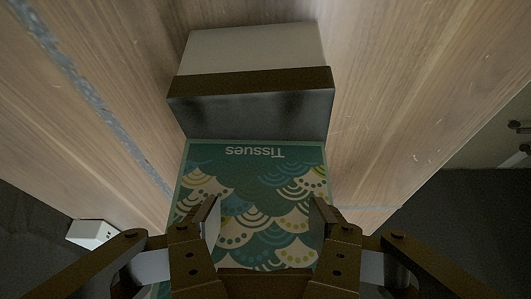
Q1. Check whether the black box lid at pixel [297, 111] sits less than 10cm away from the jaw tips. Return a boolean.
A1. true

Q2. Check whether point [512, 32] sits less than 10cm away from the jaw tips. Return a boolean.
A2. false

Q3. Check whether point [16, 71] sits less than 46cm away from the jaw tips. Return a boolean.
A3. true

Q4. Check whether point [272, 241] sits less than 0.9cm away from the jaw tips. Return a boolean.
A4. false

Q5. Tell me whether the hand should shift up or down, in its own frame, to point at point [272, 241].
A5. down

